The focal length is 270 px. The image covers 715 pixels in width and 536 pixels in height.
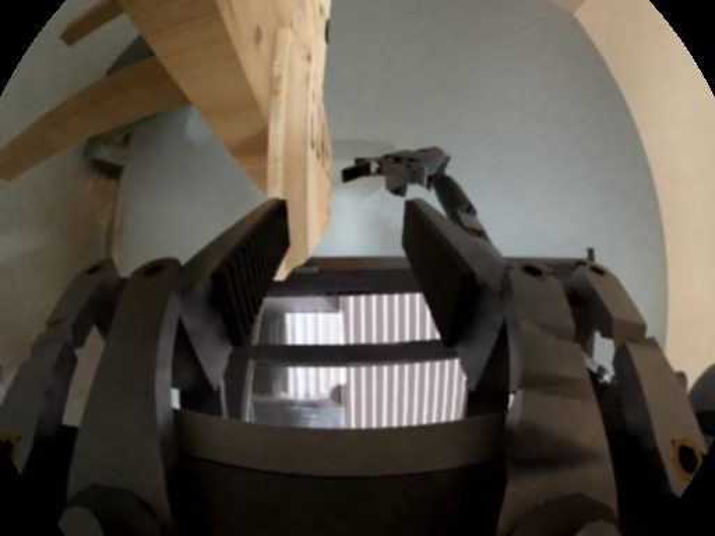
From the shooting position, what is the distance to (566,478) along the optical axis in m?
0.01

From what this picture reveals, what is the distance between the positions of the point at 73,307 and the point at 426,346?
0.60 meters

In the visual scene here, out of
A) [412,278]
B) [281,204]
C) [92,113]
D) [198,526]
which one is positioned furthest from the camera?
[412,278]

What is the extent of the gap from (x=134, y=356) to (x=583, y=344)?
7.7 cm

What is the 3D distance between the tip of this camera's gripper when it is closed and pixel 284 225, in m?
0.03

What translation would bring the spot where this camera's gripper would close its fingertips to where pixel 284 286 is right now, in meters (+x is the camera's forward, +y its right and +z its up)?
(0.562, -0.181, -0.068)

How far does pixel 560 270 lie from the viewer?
28.09 inches

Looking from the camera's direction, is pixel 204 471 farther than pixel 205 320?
No

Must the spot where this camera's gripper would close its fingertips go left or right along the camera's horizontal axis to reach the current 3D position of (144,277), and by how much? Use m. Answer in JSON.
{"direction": "left", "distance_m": 0.031}

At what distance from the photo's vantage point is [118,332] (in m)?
0.02

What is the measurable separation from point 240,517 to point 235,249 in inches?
2.21

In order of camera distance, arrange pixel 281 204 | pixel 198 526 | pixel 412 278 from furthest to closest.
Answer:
pixel 412 278 > pixel 281 204 > pixel 198 526

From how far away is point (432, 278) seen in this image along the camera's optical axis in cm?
7.2

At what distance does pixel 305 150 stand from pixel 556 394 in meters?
0.13

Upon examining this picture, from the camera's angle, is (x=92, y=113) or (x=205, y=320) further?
(x=92, y=113)

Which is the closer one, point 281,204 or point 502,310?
point 502,310

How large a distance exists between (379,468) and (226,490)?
1.3 centimetres

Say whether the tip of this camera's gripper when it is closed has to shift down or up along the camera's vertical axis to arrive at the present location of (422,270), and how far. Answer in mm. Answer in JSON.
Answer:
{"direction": "down", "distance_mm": 20}

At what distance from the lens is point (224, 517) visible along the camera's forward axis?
13 millimetres

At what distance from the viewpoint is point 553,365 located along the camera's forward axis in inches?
0.87

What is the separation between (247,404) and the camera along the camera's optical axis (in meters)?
0.49

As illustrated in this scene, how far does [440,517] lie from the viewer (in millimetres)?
14

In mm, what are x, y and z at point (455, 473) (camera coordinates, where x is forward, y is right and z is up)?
(18, 8, -18)

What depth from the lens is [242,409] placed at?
1.553 ft

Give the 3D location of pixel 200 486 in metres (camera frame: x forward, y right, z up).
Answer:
(0.015, -0.013, -0.018)

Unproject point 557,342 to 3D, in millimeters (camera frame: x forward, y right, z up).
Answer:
(25, 23, -9)

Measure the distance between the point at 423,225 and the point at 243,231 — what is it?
0.05 metres
